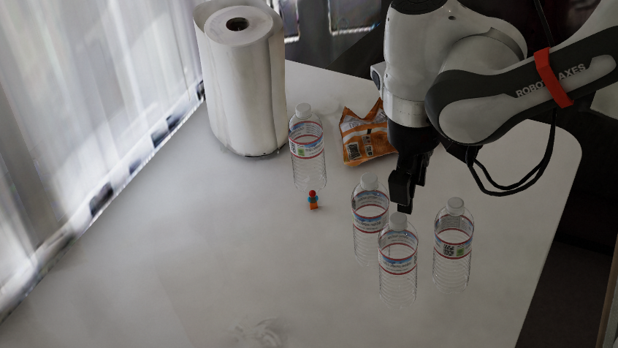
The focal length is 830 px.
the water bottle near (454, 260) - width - 0.06 metres
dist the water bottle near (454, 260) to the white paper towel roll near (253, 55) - 0.52 metres
